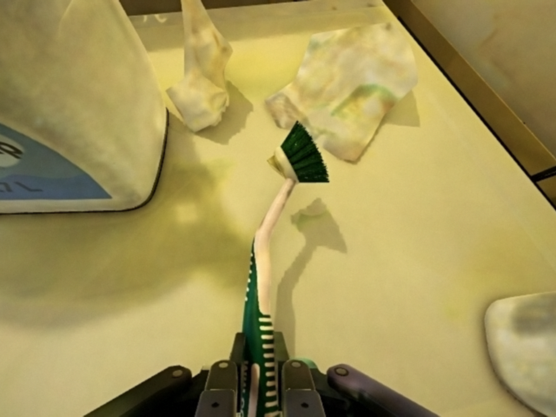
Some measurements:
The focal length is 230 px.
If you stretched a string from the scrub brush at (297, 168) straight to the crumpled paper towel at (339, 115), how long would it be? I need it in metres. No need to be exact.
I'd say 0.16 m.
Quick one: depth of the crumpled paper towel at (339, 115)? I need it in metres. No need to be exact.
Approximately 0.30 m.
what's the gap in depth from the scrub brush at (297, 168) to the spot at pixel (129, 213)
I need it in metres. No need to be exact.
Roughly 0.05 m.
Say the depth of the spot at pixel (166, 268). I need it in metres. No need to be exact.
Estimated at 0.21 m.
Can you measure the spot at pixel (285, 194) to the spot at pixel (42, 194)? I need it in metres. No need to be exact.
Around 0.22 m.
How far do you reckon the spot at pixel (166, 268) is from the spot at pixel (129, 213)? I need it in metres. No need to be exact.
I get 0.07 m.
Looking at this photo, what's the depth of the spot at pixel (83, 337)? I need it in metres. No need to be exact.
Somewhere near 0.18 m.
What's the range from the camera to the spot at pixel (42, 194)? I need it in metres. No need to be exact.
Maybe 0.19 m.
